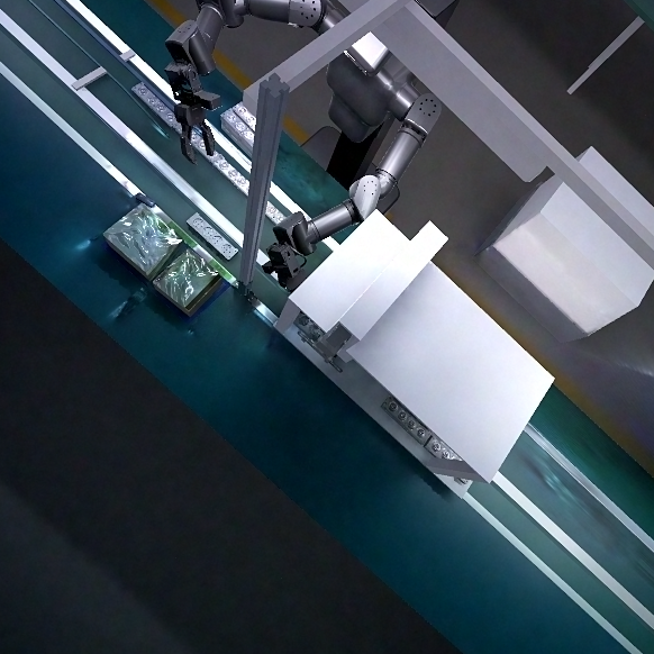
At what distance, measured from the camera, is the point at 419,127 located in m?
1.29

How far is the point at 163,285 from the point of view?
1.39 meters

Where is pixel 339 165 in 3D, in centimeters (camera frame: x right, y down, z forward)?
(6.3, -78.8, 203.5)

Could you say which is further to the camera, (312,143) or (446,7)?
(312,143)

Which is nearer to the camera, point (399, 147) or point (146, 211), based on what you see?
point (399, 147)

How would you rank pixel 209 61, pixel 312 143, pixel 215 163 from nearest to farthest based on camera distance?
1. pixel 209 61
2. pixel 215 163
3. pixel 312 143

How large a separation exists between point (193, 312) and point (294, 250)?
44.7cm

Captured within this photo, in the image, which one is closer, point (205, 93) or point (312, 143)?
point (205, 93)

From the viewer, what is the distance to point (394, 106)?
1332 mm

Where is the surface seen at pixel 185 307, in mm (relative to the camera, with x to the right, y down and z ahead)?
(-494, -70, 1459)

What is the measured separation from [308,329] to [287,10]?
101.9cm

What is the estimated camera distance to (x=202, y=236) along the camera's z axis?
4.971 feet

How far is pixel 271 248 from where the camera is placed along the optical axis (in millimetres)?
1318

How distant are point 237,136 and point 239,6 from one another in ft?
1.31

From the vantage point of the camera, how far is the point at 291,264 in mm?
1298

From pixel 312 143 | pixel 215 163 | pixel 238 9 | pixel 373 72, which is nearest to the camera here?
pixel 373 72

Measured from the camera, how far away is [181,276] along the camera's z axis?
139.4 centimetres

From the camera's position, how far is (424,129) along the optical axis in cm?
128.9

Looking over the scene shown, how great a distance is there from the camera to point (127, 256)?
1380mm

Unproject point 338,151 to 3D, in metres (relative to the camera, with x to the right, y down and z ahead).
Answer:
(0.056, -0.829, 1.965)

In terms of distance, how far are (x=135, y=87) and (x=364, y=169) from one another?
1051 mm

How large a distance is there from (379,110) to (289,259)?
0.58 meters
